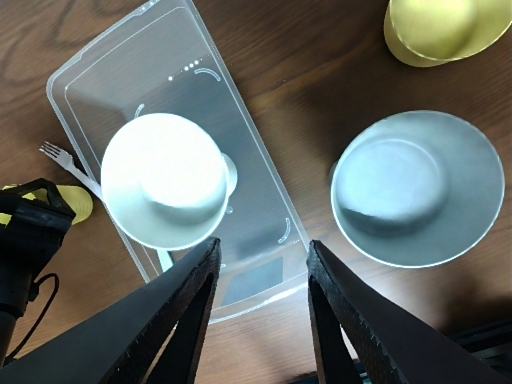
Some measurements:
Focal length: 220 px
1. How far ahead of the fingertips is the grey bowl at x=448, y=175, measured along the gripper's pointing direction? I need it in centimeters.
Approx. 11.3 cm.
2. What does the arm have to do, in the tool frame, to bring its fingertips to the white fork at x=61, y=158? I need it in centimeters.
The fingertips will meet the white fork at x=61, y=158 after a gripper-frame move of 32.7 cm to the left, 5.7 cm down and 24.8 cm forward.
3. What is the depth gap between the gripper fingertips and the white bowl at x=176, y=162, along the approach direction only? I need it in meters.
I'd say 0.143 m.
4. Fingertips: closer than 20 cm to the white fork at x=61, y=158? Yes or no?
No
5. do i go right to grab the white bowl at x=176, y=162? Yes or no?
No
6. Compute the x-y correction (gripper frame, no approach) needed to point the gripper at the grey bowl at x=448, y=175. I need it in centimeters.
In gripper coordinates, pointing the fingers straight at the grey bowl at x=448, y=175 calls for a shift of 16.1 cm to the right and 1.3 cm down.
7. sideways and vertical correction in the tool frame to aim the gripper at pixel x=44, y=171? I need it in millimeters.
To center pixel x=44, y=171 on the tool axis, the gripper moves 366 mm to the left and 81 mm down.
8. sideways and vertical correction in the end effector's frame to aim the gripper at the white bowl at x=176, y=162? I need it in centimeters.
Go 9.5 cm to the left and 1.8 cm down.
